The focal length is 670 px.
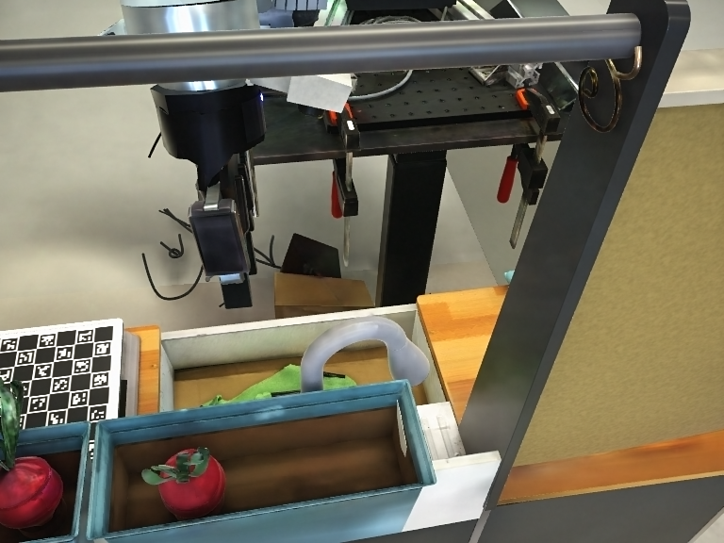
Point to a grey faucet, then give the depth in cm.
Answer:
(348, 332), 55.9 cm

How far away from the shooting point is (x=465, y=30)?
323mm

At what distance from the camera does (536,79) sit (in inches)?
37.94

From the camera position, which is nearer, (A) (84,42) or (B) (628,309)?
(A) (84,42)

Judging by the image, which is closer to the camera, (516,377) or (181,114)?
(181,114)

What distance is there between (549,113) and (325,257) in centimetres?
77.9

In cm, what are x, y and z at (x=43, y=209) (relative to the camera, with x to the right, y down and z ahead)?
(-84.3, -16.4, 178.5)

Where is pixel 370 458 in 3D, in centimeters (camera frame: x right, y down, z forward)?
(0.8, 16.7, 60.1)

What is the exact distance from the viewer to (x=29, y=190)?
1.83 m

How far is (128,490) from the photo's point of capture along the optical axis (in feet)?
1.87

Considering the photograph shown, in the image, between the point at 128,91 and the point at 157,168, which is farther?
the point at 128,91

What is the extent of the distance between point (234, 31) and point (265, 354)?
622mm

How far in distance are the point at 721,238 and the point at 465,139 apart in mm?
447

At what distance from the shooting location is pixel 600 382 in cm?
60.9

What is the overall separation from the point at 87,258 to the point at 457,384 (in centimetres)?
120.0

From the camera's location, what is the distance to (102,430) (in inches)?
21.54

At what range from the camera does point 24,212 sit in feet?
5.82

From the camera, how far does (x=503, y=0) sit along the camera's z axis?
1.13 meters

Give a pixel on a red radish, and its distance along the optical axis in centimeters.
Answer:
(189,492), 51.4 centimeters
